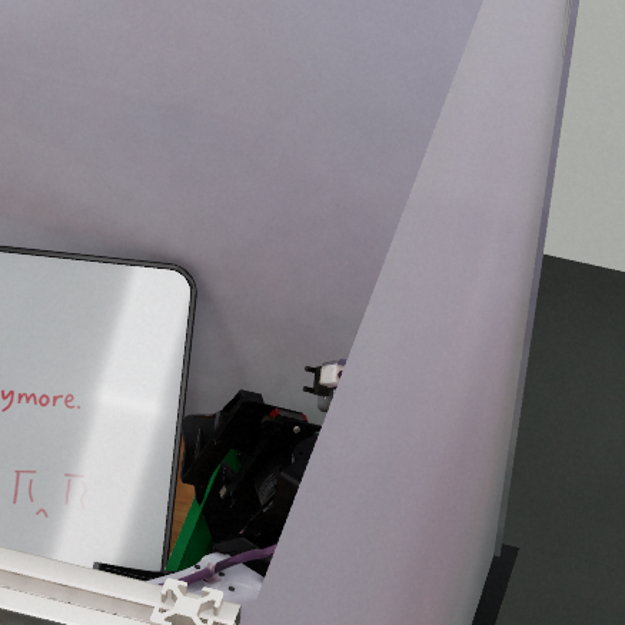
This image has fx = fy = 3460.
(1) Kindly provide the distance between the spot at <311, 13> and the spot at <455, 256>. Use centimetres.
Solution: Just about 51 cm.
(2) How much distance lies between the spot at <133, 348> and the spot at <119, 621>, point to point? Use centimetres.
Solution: It comes to 131 cm.
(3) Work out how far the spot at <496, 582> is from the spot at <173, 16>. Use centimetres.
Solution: roughly 65 cm
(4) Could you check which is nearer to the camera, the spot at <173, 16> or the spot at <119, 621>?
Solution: The spot at <119, 621>, I think.
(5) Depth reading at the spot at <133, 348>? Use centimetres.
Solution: 302 cm from the camera.
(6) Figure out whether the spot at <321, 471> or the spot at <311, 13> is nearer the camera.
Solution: I'd say the spot at <321, 471>.
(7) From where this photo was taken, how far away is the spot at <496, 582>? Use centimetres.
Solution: Its depth is about 316 cm.
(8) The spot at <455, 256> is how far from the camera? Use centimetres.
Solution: Approximately 234 cm.
